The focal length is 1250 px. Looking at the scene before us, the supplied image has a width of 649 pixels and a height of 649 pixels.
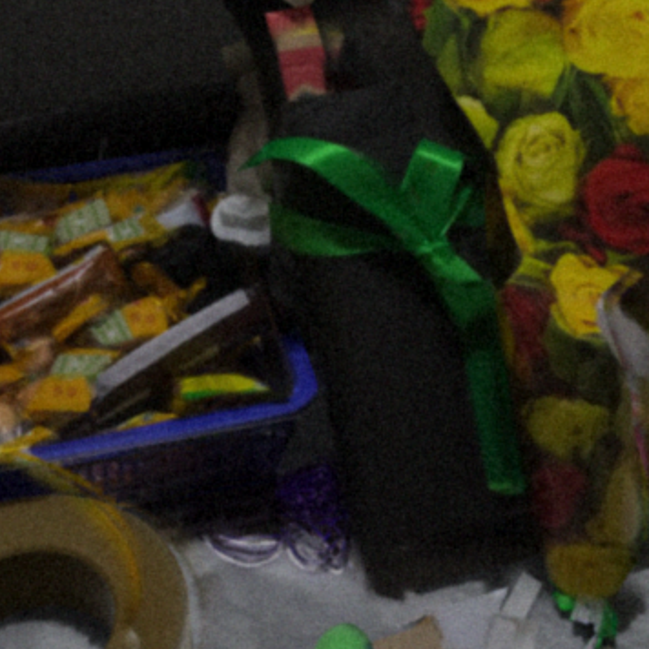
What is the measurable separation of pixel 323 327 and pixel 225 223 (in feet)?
0.31

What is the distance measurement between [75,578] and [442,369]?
20.4 cm

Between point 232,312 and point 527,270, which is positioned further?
point 232,312

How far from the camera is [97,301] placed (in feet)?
2.14

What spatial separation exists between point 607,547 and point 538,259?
146mm

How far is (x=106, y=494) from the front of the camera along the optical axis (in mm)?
658

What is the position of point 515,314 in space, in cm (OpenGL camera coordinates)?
(8.6, 0.5, -56.7)

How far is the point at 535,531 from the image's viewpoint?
63.3cm

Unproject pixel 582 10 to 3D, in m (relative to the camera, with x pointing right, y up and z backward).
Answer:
(0.118, 0.144, -0.565)

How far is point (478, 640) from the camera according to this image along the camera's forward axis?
0.62 meters

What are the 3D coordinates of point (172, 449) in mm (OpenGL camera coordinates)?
(-77, -63, -638)

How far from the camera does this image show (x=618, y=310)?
62.3cm

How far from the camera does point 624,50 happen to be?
22.38 inches

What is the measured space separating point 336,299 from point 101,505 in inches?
6.06

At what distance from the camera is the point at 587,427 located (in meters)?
0.57

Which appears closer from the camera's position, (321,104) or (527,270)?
(527,270)

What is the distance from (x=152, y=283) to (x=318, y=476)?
0.453 ft

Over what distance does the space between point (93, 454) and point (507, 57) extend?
0.906 ft

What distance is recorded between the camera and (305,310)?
643 mm

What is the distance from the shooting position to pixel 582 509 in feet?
1.98
